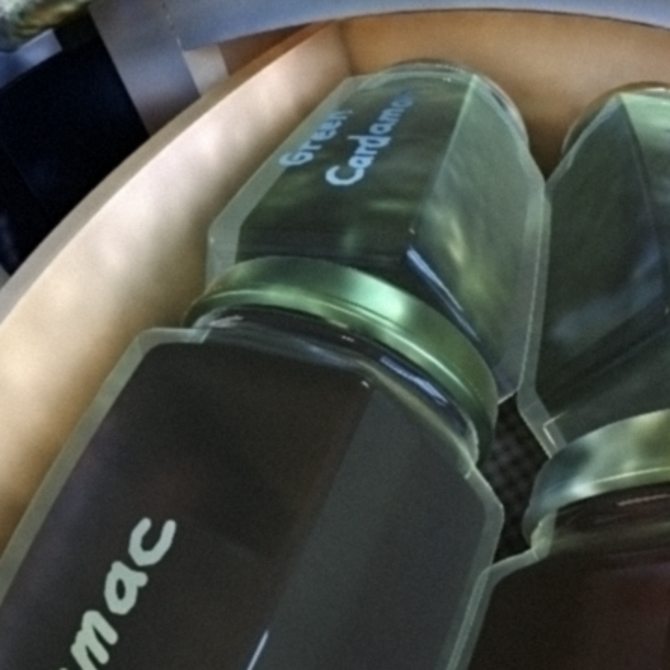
Would the surface at x=49, y=346 be more than 0.04 meters from the camera in this shot?
=> yep
Which lies at the greater depth: the surface at x=186, y=245 or the surface at x=85, y=361?
=> the surface at x=186, y=245
ok so the surface at x=457, y=32 and the surface at x=186, y=207, which one is further away from the camera in this shot
=> the surface at x=457, y=32
Say the depth of the surface at x=150, y=174.
=> 0.091 meters
Quick one: depth of the surface at x=204, y=307?
=> 0.076 meters
What's the spatial distance between the surface at x=49, y=346 and the surface at x=204, y=307?
=> 0.032 meters
